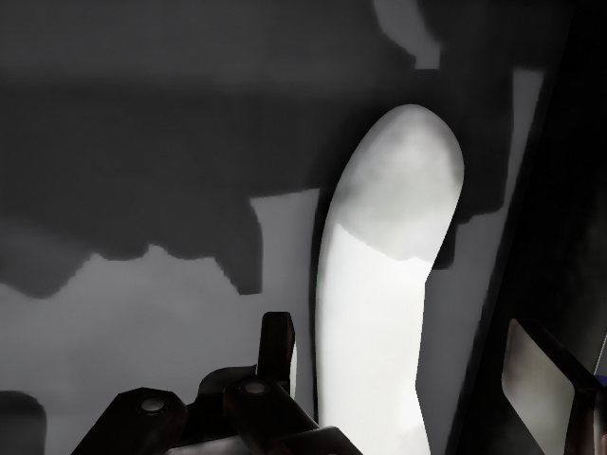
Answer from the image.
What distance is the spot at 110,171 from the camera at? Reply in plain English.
The spot at 110,171 sits about 17.2 cm away.

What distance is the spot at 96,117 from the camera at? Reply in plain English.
The spot at 96,117 sits about 16.7 cm away.

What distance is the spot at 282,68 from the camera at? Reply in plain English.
The spot at 282,68 sits about 17.6 cm away.

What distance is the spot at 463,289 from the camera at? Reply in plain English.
The spot at 463,289 sits about 21.0 cm away.

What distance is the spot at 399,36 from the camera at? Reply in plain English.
The spot at 399,36 sits about 18.1 cm away.

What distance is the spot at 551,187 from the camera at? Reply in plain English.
The spot at 551,187 sits about 19.3 cm away.

